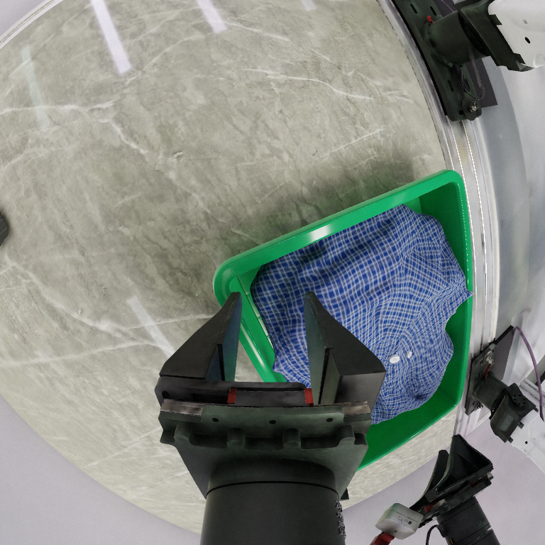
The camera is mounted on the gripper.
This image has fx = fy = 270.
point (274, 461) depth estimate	83 millimeters
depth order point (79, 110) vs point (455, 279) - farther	point (455, 279)
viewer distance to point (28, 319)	213 millimeters
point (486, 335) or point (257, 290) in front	point (257, 290)
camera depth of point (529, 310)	415 millimeters
